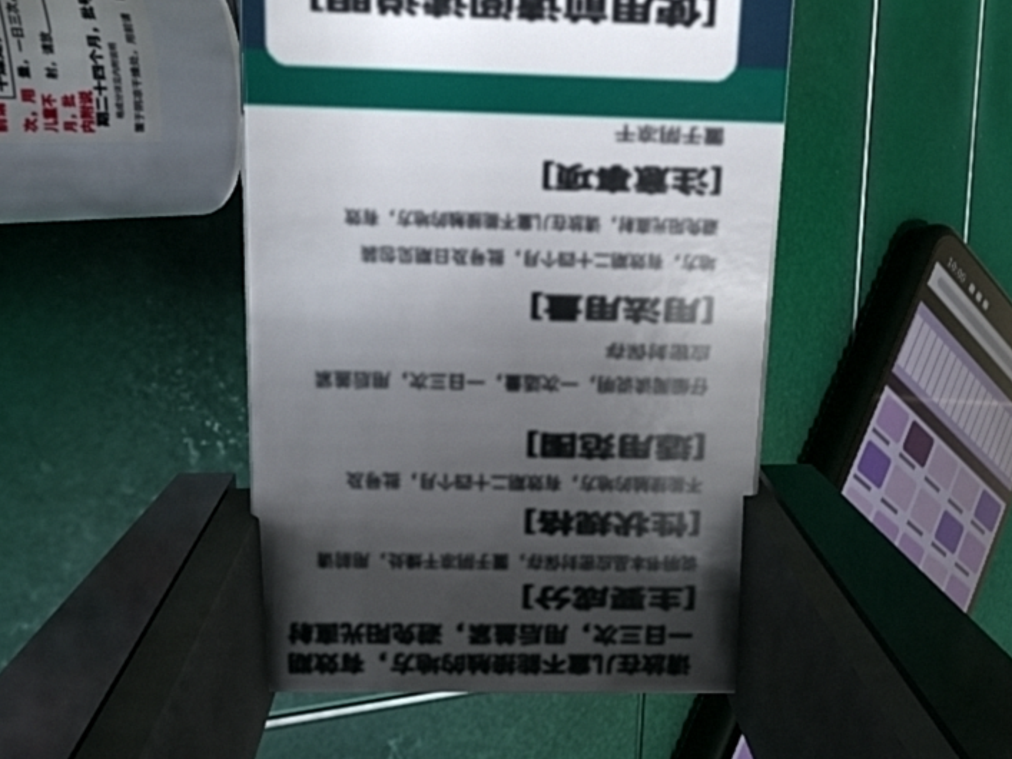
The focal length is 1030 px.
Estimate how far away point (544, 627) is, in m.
0.072
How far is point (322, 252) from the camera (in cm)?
6.6
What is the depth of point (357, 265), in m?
0.066
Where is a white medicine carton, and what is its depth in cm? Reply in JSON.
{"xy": [415, 192], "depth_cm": 6.5}
